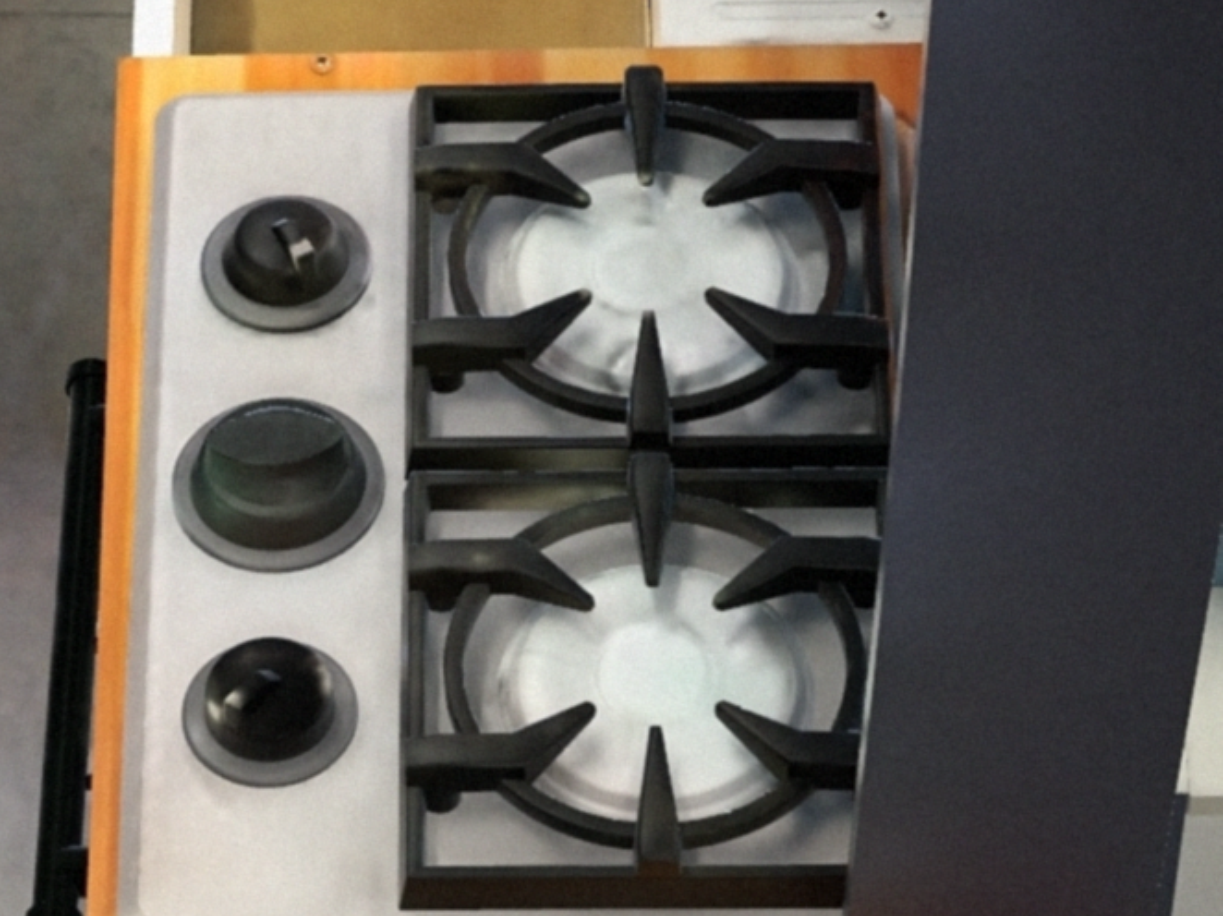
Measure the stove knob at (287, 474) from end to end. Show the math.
Physical size ≈ 5.0 cm
Edge pixels: (188, 474), (367, 474)
Size in the image = 367 - 188 = 179 px
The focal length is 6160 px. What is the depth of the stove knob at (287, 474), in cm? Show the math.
Depth = focal length · physical size / size in the image = 6160 · 5.0 / 179 = 172.1 cm
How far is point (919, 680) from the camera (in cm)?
150.7
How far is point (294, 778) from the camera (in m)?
1.670
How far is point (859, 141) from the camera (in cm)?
179.2
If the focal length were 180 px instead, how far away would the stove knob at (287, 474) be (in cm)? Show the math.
Depth = focal length · physical size / size in the image = 180 · 5.0 / 179 = 5.0 cm
